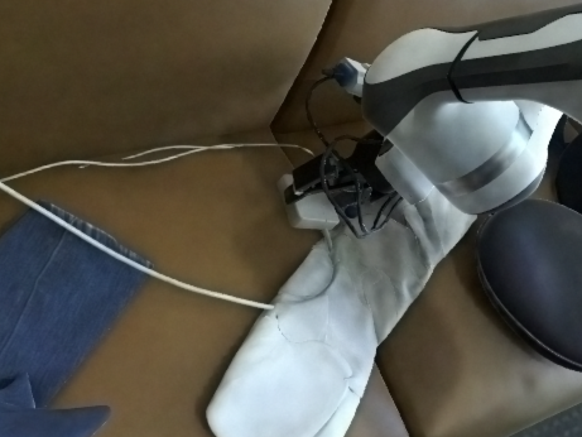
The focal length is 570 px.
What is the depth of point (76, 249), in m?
0.624
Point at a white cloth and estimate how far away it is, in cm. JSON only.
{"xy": [284, 407], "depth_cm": 63.0}
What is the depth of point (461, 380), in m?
0.738
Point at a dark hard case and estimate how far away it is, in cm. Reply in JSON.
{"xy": [573, 318], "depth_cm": 71.3}
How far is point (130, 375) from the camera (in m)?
0.624
